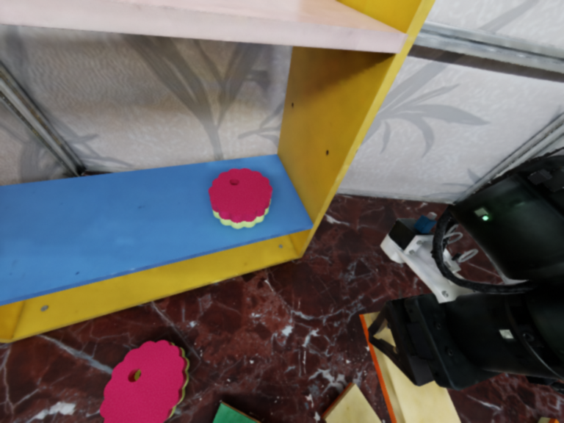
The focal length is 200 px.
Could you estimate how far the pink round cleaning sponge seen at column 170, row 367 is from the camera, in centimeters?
Its depth is about 29.8 cm.

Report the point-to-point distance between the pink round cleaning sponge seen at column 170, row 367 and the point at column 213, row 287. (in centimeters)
About 13.7 cm.

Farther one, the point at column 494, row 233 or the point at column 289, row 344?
The point at column 289, row 344 is farther.

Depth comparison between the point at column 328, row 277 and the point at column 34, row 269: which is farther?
The point at column 328, row 277 is the more distant one.

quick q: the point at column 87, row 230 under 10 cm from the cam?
No

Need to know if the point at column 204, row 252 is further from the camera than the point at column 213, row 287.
No

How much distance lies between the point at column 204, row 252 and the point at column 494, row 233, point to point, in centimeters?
Roughly 31.0 cm.

